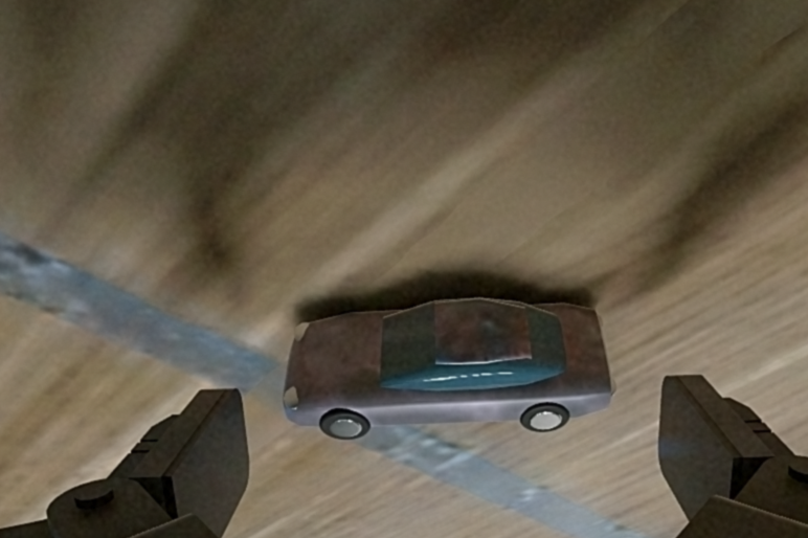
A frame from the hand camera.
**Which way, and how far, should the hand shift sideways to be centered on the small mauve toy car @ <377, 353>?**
Left 0.7 inches.

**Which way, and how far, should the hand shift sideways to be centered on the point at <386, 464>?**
Left 0.8 inches.

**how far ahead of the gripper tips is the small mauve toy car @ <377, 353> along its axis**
~0.3 inches.

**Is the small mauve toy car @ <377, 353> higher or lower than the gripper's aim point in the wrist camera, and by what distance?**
Up 0.4 inches.

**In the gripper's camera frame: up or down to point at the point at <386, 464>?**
Down.

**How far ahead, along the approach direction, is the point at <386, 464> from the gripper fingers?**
~2.5 inches.

